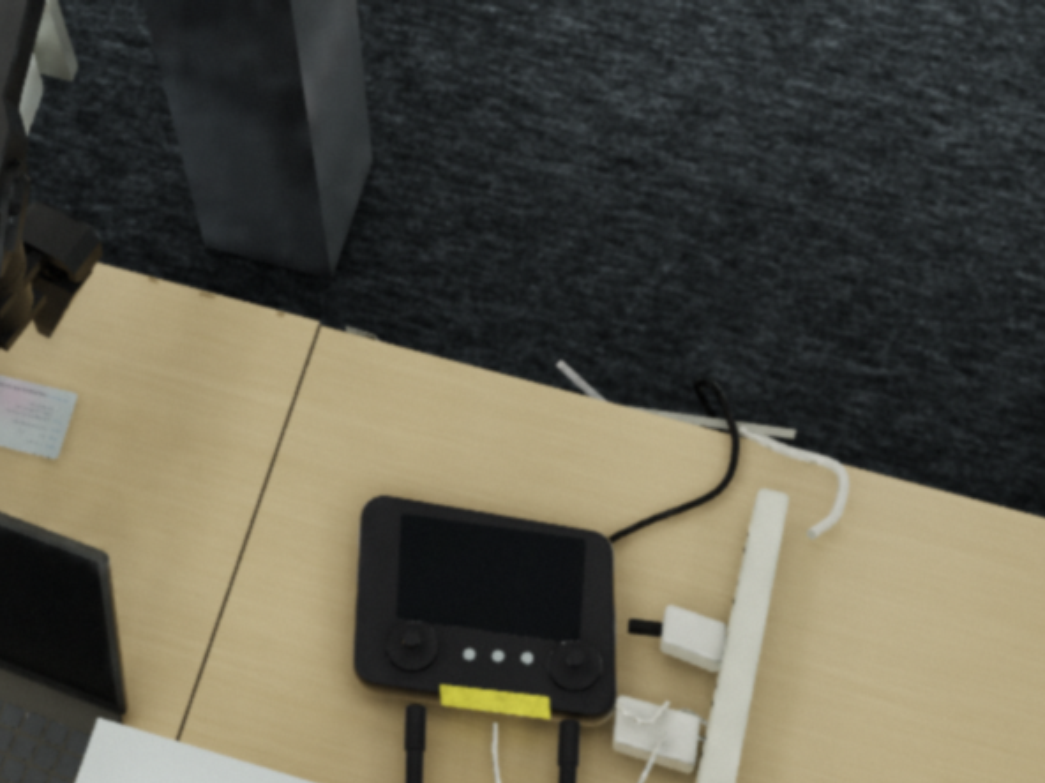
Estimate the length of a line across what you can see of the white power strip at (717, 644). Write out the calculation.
Real size ≈ 6.7 cm
Opposite edges: (662, 634), (758, 652)
Size in pixels = √((758 - 662)² + (652 - 634)²) = 98 px
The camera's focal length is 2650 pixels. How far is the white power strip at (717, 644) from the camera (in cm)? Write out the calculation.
Distance = focal length × real size / size in pixels = 2650 × 6.7 / 98 = 181.2 cm
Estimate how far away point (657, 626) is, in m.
1.85
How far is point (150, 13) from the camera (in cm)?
231.5
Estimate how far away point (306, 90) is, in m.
2.37
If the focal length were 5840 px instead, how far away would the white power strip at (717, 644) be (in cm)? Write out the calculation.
Distance = focal length × real size / size in pixels = 5840 × 6.7 / 98 = 399.3 cm
